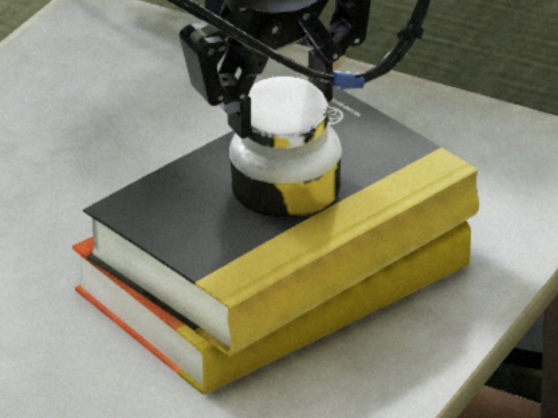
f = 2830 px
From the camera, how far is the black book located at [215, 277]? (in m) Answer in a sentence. The scene depth at the black book located at [215, 277] is 1.95 m.
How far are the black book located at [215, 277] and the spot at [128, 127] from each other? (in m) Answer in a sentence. The 3D distance between the black book located at [215, 277] and the spot at [128, 127] comes to 0.34 m.
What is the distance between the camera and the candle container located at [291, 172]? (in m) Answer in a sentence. Measured from the camera, the candle container located at [291, 172] is 1.98 m away.
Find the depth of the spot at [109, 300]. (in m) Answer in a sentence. In this image, the depth of the spot at [109, 300] is roughly 2.06 m.
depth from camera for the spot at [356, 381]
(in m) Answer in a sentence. The range from the camera to the spot at [356, 381] is 1.99 m.
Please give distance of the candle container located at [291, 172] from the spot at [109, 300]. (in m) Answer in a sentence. The candle container located at [291, 172] and the spot at [109, 300] sit about 0.18 m from each other.
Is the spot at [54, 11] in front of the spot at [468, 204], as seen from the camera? Nope.
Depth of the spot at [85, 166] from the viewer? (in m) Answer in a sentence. Looking through the camera, the spot at [85, 166] is about 2.22 m away.
